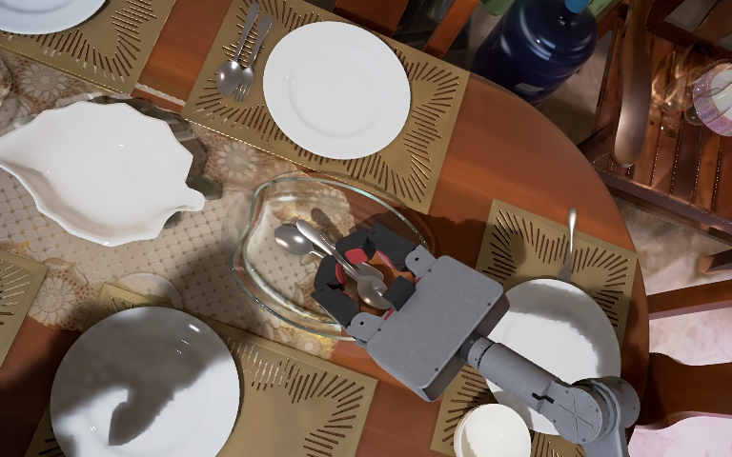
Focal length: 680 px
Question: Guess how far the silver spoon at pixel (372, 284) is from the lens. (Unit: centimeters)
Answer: The camera is 107.5 cm from the silver spoon at pixel (372, 284).

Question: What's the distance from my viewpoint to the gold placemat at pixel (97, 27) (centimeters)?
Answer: 112.4 cm, roughly.

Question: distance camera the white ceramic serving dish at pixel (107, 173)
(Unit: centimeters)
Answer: Maybe 106.2 cm.

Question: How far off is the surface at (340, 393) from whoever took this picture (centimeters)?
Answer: It's 106.9 cm away.

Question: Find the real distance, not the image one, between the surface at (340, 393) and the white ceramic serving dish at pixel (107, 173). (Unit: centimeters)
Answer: Best guess: 50.4 cm.

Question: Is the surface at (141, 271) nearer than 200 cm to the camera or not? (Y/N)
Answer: Y

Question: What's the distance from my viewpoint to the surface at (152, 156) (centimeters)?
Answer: Estimated at 107.7 cm.

